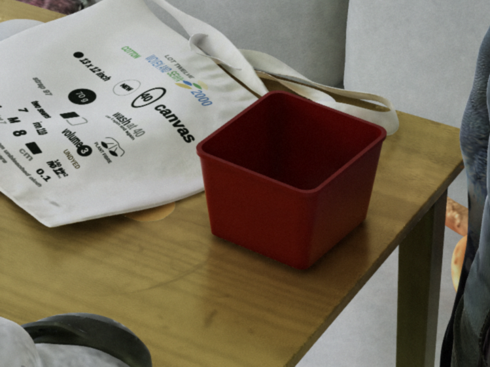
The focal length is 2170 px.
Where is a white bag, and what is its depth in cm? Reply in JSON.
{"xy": [112, 123], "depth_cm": 212.4}
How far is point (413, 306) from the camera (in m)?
2.215
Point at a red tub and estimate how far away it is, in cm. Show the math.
Pixel: (300, 205)
Edges: (196, 145), (368, 208)
Apparent size = sqrt((368 - 196)^2 + (208 - 145)^2) = 183 px
True size: about 17.5 cm
Depth = focal length * true size / apparent size = 2170 * 17.5 / 183 = 207.5 cm
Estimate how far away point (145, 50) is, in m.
2.251
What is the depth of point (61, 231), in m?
1.991
